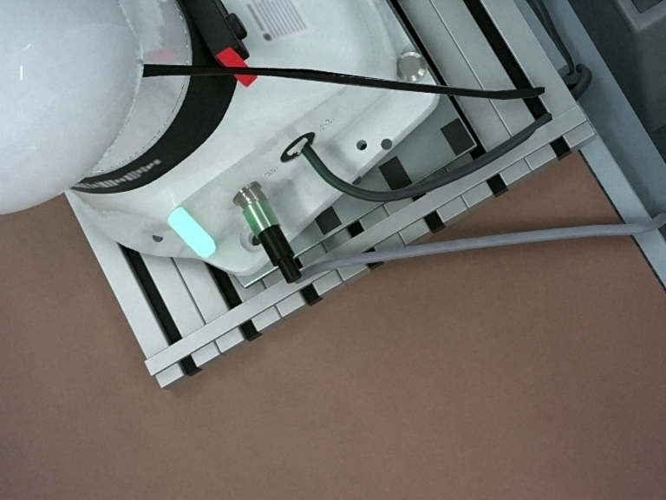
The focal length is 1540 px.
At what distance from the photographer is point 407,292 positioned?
0.856m

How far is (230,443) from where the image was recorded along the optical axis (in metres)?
0.864

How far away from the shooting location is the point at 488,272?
847mm

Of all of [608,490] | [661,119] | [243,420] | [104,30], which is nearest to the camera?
[104,30]

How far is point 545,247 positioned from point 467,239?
1.74 inches

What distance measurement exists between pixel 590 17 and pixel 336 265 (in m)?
0.892

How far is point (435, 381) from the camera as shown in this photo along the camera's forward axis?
2.766 ft

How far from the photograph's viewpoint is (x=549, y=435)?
2.702 ft

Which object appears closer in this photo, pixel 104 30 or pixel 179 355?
pixel 104 30

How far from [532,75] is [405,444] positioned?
0.214 m

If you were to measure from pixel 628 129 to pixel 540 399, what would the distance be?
0.162 metres

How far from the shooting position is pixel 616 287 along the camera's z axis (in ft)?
2.720

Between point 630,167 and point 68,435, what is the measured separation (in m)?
0.355

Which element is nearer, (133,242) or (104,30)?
(104,30)

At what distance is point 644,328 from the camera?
0.822 meters

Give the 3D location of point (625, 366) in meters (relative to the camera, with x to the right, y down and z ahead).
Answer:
(0.156, 0.062, 0.820)

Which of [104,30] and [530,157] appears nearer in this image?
[104,30]

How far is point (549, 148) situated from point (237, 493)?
10.15 inches

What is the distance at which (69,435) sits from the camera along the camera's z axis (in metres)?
0.888

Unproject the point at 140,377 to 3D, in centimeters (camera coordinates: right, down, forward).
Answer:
(-11.1, 7.3, 88.4)

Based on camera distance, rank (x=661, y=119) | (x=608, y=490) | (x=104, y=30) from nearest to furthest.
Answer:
(x=104, y=30)
(x=608, y=490)
(x=661, y=119)

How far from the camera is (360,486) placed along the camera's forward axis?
843mm

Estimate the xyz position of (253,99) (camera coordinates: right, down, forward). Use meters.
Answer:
(-0.040, -0.076, 0.773)
